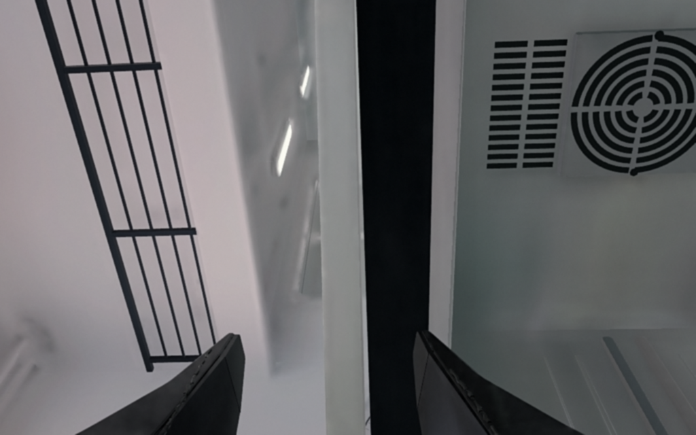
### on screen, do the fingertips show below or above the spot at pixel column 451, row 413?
above

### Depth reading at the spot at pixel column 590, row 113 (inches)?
15.3 inches

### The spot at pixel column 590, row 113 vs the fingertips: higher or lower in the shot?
higher

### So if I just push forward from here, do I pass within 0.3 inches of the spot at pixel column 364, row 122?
no

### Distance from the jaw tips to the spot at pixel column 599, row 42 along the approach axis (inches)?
9.9 inches

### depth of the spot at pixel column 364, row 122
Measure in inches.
7.1 inches

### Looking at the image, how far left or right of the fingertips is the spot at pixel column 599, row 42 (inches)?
right by 6.4 inches

